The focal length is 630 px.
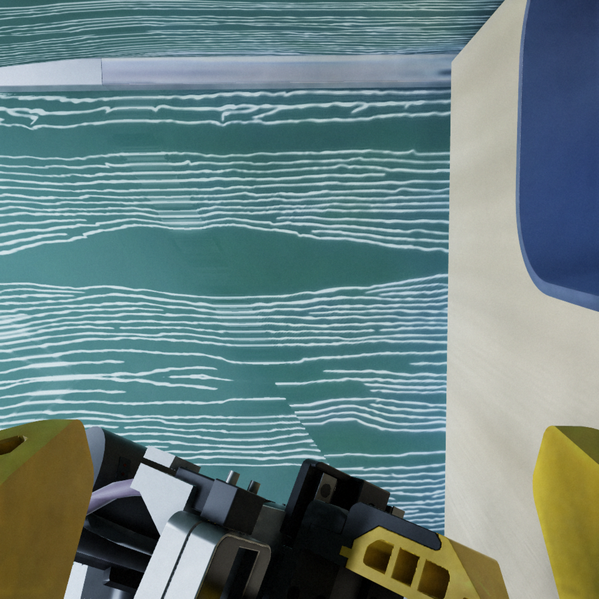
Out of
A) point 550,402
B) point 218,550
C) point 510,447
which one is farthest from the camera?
point 510,447

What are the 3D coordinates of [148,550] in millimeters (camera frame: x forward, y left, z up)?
(286, 68, -114)

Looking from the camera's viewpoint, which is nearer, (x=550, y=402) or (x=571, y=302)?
(x=571, y=302)

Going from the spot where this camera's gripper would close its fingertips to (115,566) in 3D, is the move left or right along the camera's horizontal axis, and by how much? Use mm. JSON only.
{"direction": "left", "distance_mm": 99}

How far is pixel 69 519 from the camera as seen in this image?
0.091 meters

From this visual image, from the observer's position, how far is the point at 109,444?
0.979 feet

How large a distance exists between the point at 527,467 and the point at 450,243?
34.1 centimetres

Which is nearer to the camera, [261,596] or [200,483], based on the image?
[200,483]

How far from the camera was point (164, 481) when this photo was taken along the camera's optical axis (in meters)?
0.243

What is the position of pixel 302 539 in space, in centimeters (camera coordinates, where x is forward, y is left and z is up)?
(26.1, -0.1, -9.9)

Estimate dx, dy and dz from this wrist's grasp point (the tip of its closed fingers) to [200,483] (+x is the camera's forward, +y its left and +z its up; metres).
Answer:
(0.144, 0.039, -0.047)

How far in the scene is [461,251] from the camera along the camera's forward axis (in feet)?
2.387

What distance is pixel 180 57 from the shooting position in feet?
2.652

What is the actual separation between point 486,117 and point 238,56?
1.145 ft

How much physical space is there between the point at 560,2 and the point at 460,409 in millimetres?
518

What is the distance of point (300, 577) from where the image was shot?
0.258 metres

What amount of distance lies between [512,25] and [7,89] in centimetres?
63.6

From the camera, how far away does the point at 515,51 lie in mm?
533

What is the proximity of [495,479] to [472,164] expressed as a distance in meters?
0.327

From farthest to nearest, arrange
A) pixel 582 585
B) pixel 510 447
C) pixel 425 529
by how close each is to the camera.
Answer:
pixel 510 447 → pixel 425 529 → pixel 582 585

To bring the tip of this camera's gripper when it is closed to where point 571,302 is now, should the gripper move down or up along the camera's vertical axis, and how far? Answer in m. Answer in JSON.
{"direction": "up", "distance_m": 0.021}

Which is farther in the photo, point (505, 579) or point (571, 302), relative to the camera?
point (505, 579)

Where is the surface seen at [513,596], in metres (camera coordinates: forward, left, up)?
(0.551, -0.187, -0.260)

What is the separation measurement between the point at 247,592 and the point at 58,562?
0.527 ft

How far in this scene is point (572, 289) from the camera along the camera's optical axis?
0.260m

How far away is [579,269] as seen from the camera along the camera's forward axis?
299 millimetres

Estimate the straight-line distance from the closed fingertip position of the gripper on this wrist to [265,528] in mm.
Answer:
193
